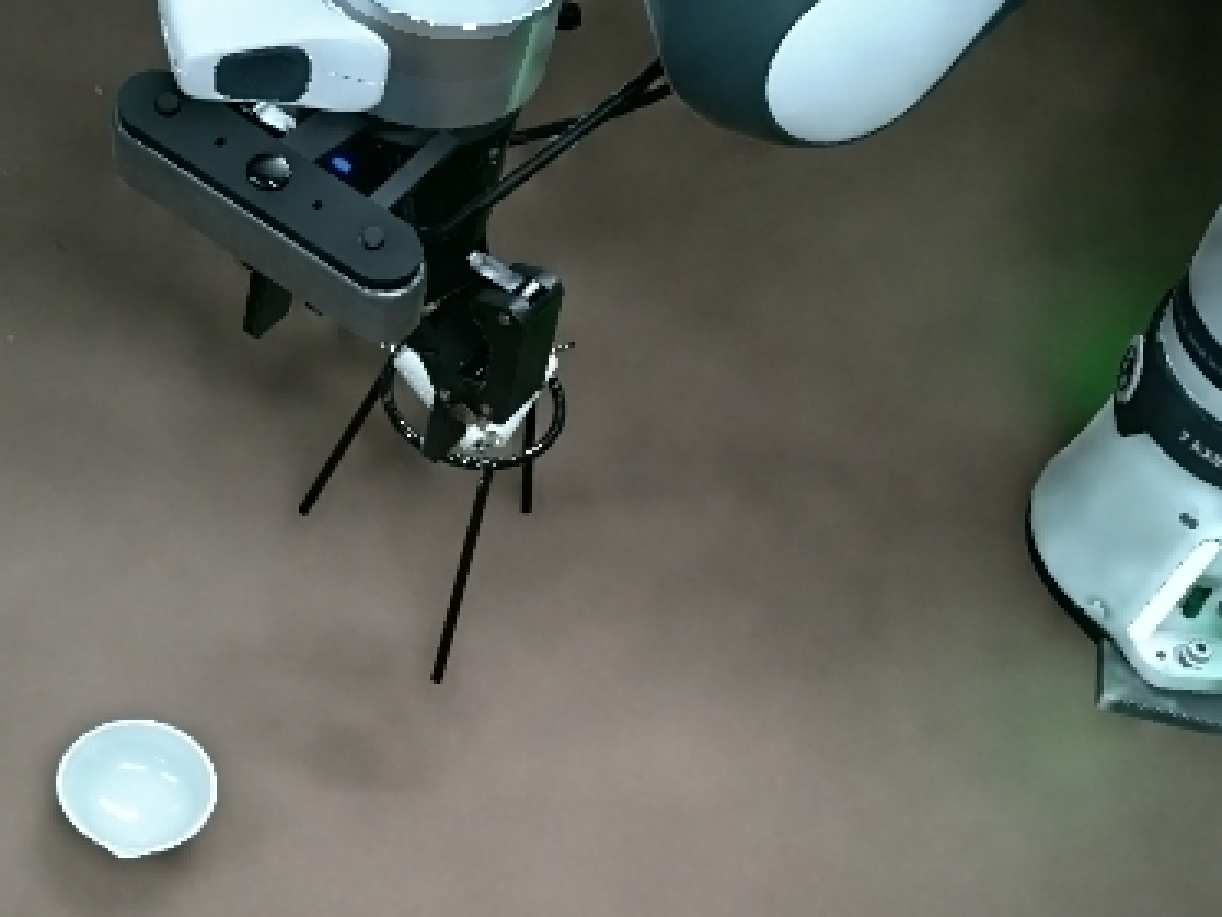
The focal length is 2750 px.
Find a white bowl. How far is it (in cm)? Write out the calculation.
Pixel: (136, 793)
Edge pixels: (85, 734), (188, 837)
Span in the image = sqrt((188 - 85)**2 + (837 - 734)**2) = 146 px
Physical span ~ 6.3 cm
Depth = focal length * physical span / span in the image = 2750 * 6.3 / 146 = 118.7 cm
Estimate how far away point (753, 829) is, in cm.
125.8
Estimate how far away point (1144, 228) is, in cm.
155.1
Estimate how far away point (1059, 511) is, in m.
1.37
